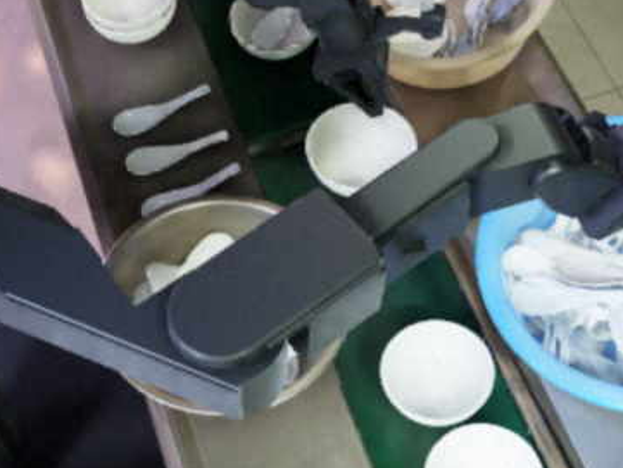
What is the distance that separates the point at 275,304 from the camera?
0.96 m

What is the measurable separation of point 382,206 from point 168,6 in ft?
2.14

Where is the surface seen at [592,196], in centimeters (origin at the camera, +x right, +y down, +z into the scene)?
(23.8, -3.2, 110.4)

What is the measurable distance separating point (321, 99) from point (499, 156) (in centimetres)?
57.9

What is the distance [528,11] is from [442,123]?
18.1 cm

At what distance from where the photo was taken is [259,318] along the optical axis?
3.123 ft

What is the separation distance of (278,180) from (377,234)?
0.55 m

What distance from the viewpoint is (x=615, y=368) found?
1.32m

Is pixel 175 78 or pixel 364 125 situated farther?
pixel 175 78

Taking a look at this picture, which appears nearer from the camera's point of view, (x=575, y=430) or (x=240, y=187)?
(x=575, y=430)

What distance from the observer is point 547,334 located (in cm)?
131.2

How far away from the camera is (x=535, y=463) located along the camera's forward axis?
1.29 metres

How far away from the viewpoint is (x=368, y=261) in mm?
975

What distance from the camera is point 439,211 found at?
103.4cm

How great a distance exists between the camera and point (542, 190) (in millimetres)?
1076

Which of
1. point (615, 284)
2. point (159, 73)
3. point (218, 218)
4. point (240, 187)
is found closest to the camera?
point (615, 284)

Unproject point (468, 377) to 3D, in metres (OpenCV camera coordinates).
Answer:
(0.166, 0.152, 1.383)
